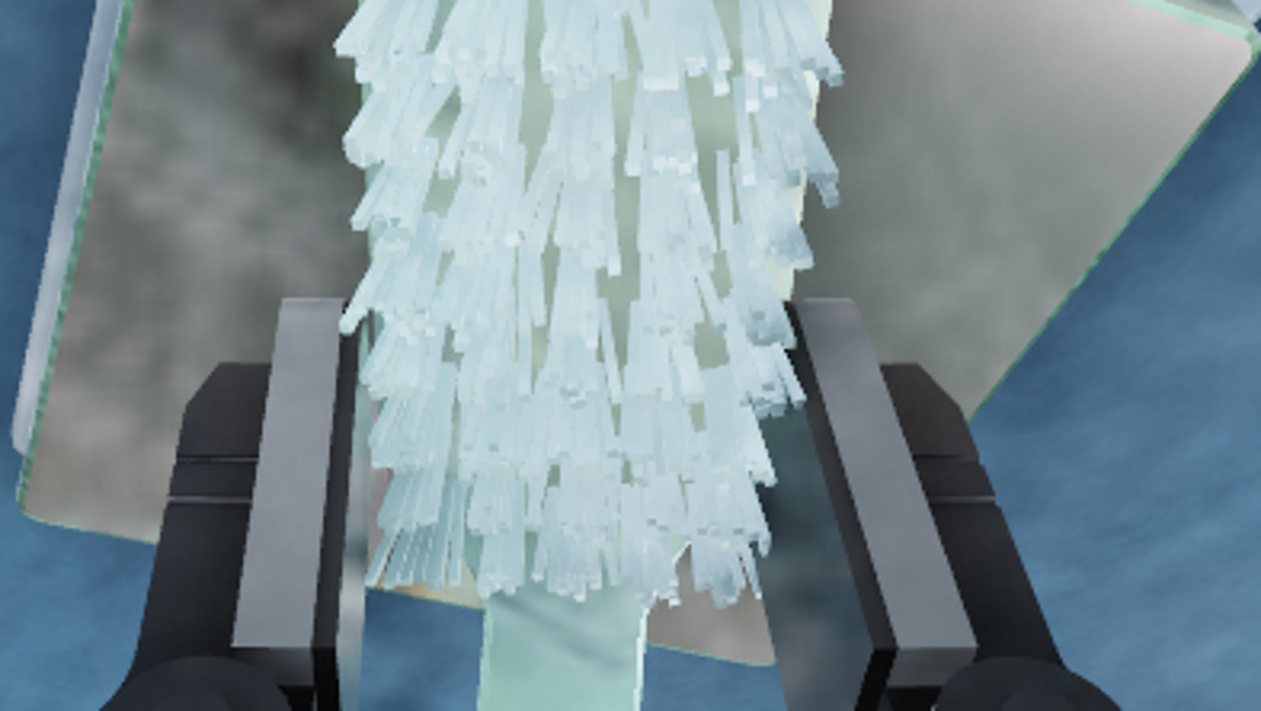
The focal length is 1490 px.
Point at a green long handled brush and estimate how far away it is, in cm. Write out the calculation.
Pixel: (532, 62)
Endpoints: (375, 338), (783, 352)
Size in pixels = sqrt((783 - 375)^2 + (352 - 338)^2) = 408 px
Real size: about 3.2 cm
Distance from the camera = focal length * real size / size in pixels = 1490 * 3.2 / 408 = 11.7 cm
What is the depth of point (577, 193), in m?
0.109
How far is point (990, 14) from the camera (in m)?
0.133
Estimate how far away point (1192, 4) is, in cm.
13.3
